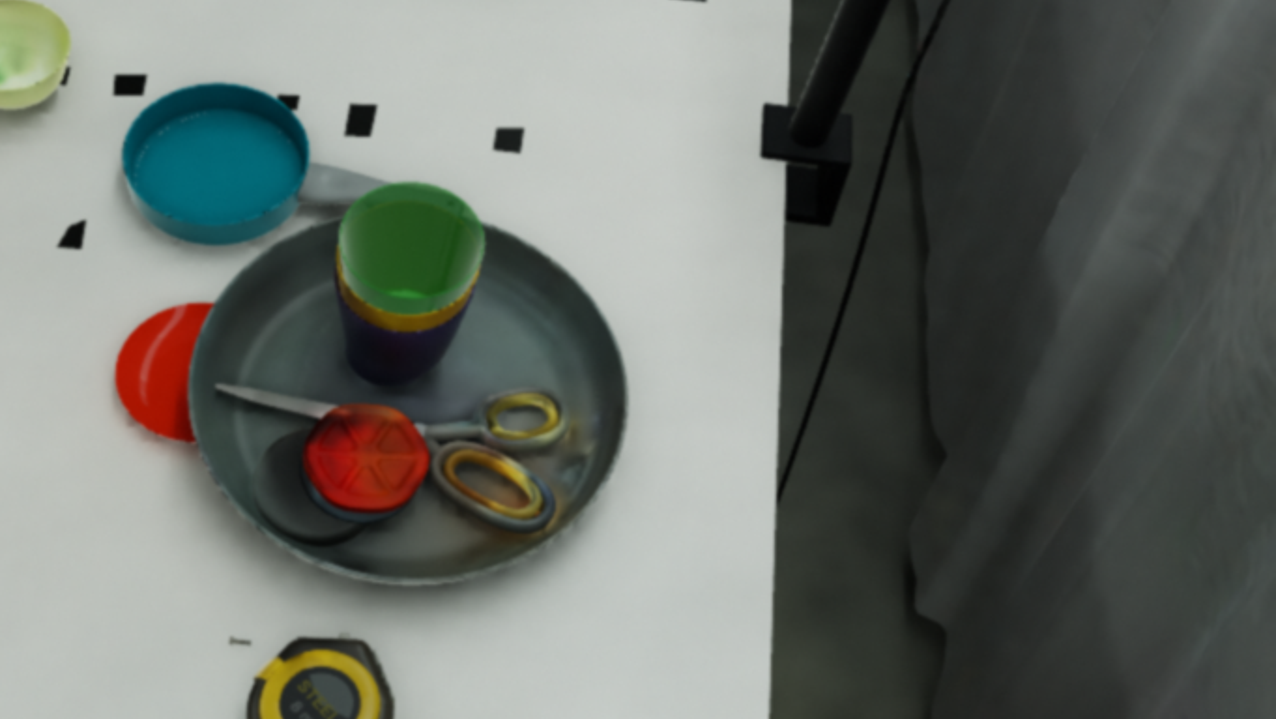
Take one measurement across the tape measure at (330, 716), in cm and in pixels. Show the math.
True size ≈ 7.4 cm
Edge pixels: (246, 716), (394, 716)
Size in the image = 394 - 246 = 148 px
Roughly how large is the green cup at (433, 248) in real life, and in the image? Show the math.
True size ≈ 7.9 cm
Edge pixels: (339, 248), (484, 248)
Size in the image = 484 - 339 = 145 px
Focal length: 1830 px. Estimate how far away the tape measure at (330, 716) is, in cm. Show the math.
Distance from the camera = focal length * true size / size in the image = 1830 * 7.4 / 148 = 91.5 cm
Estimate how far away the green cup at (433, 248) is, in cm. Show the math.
Distance from the camera = focal length * true size / size in the image = 1830 * 7.9 / 145 = 99.7 cm
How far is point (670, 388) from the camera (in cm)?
109.8
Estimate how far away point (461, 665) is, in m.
0.990
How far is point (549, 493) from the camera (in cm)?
102.5
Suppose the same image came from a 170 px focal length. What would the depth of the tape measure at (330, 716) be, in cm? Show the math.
Distance from the camera = focal length * true size / size in the image = 170 * 7.4 / 148 = 8.5 cm
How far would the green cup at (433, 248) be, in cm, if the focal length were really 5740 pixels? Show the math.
Distance from the camera = focal length * true size / size in the image = 5740 * 7.9 / 145 = 312.7 cm
